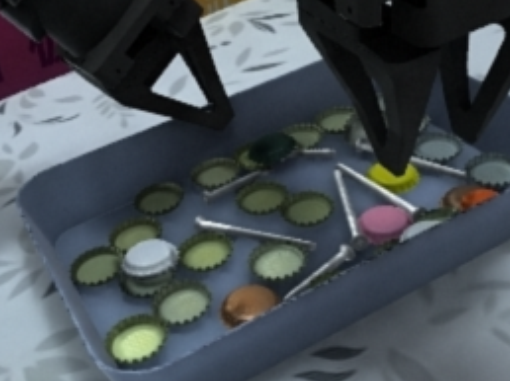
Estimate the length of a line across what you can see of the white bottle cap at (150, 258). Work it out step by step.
True span ≈ 3.1 cm
Edge pixels: (124, 272), (175, 246)
Span in the image = √((175 − 124)² + (272 − 246)²) = 57 px
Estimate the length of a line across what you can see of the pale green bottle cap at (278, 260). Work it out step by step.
True span ≈ 3.2 cm
Edge pixels: (247, 260), (307, 260)
Span in the image = 307 − 247 = 60 px
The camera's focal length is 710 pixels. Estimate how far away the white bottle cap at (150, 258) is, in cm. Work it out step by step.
Distance = focal length × true span / span in the image = 710 × 3.1 / 57 = 38.6 cm
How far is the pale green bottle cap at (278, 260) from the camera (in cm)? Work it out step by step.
Distance = focal length × true span / span in the image = 710 × 3.2 / 60 = 37.9 cm
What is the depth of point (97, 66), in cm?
36.4
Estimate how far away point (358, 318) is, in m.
0.34
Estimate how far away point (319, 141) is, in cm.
45.5
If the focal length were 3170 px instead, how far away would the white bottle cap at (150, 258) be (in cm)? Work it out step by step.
Distance = focal length × true span / span in the image = 3170 × 3.1 / 57 = 172.4 cm
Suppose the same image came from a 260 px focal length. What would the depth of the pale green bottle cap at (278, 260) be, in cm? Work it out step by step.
Distance = focal length × true span / span in the image = 260 × 3.2 / 60 = 13.9 cm
